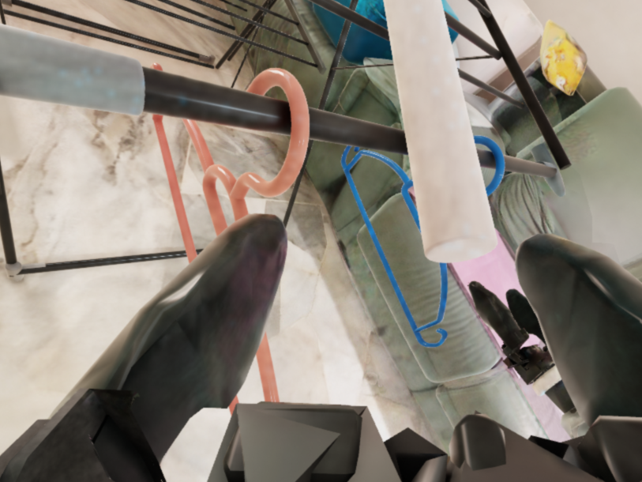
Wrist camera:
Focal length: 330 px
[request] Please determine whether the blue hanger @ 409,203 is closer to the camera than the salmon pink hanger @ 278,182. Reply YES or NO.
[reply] NO
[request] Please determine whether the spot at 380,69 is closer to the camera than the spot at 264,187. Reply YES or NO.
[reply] NO
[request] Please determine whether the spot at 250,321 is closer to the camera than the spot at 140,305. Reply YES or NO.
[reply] YES
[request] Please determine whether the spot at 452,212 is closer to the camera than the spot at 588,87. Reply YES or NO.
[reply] YES
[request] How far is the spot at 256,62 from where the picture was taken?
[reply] 57.1 inches
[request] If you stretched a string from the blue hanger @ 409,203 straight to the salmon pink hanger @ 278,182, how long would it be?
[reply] 9.0 inches
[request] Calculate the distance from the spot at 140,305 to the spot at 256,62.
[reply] 41.6 inches
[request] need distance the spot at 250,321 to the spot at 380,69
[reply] 40.8 inches
